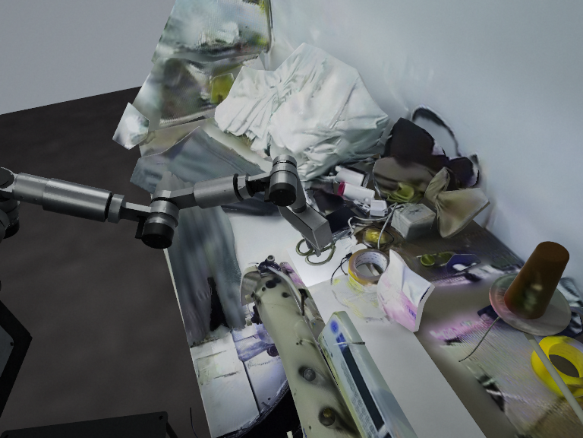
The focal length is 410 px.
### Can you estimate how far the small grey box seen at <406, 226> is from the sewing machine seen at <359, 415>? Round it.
26 in

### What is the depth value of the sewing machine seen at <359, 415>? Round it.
24 in

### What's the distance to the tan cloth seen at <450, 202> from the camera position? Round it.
45 in

